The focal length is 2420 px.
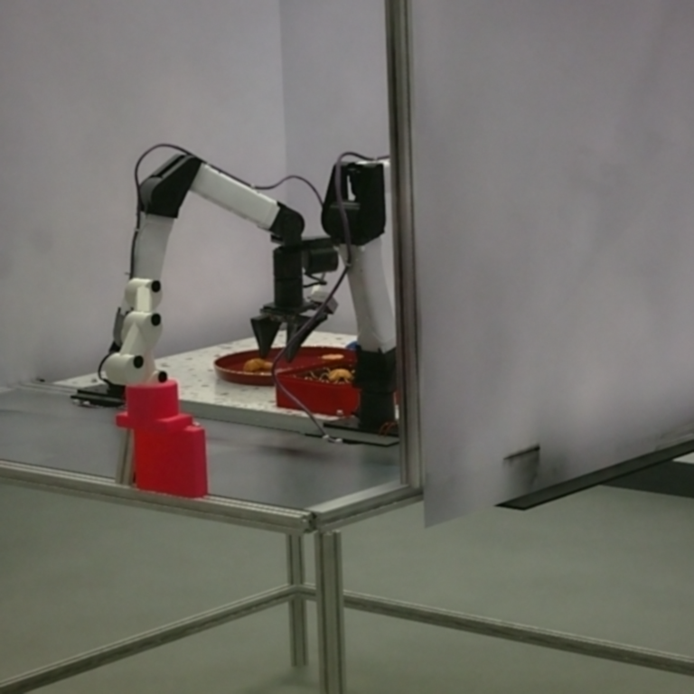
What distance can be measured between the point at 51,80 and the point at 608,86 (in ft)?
3.98

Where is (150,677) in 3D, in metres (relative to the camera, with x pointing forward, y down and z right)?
(5.404, 0.736, -0.438)

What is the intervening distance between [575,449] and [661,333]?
0.31 m

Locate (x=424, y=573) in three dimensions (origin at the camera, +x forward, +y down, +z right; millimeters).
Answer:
(6172, 576, 197)

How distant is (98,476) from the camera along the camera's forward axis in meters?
3.87

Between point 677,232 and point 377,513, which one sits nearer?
point 377,513

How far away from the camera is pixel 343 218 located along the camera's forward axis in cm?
397.6

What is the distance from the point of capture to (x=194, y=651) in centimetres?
558.7

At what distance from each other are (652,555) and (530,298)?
2.47 meters

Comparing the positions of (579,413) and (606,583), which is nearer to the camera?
(579,413)

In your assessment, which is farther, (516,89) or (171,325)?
(171,325)

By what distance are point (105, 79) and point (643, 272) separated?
1247 mm

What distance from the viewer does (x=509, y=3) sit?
3805 mm

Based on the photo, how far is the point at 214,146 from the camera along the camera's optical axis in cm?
505.3

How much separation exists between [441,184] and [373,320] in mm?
413

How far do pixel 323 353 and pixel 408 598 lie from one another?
1.28 meters

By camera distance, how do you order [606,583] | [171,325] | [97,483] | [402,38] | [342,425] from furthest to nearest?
[606,583], [171,325], [342,425], [97,483], [402,38]

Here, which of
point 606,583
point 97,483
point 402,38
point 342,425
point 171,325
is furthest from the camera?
point 606,583

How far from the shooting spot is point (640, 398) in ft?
13.77

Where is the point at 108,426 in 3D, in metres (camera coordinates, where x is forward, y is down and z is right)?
(4.261, 0.139, -0.418)

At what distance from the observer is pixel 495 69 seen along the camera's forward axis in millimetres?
3792

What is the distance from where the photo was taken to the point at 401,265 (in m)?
3.67

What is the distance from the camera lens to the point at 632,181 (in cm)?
411.5
